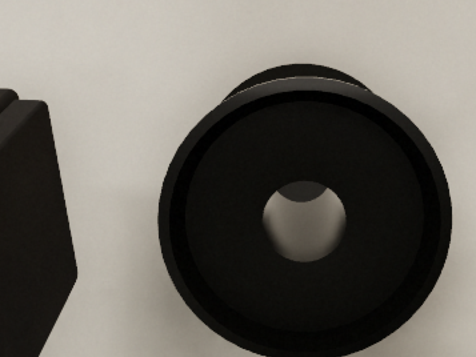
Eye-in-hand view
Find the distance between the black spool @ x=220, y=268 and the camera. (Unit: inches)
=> 2.9 inches.
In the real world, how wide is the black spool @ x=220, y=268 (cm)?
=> 3.1 centimeters.
